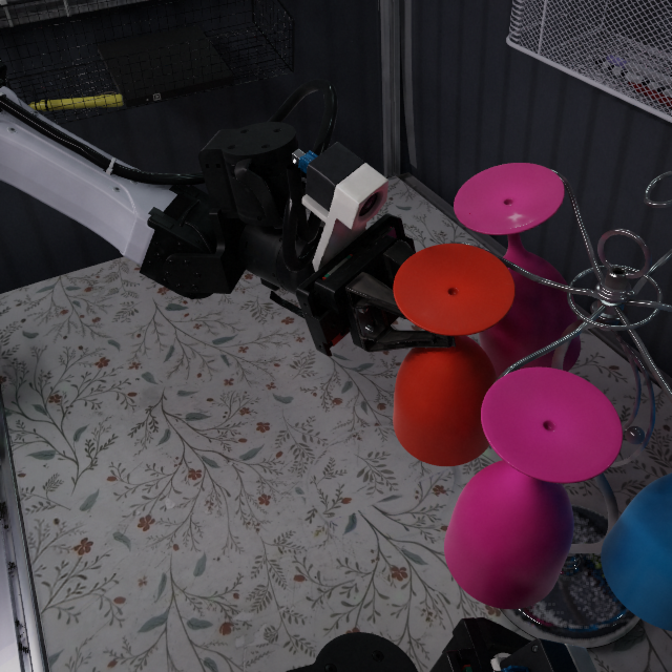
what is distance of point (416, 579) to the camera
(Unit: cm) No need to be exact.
68
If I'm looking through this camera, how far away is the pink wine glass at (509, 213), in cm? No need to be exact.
50
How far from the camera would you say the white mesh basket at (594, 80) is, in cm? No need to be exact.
66
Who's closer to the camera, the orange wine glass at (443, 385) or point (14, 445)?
orange wine glass at (443, 385)
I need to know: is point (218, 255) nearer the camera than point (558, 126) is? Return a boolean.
True
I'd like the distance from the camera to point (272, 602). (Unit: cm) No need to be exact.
67
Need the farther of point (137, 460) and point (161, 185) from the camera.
point (137, 460)
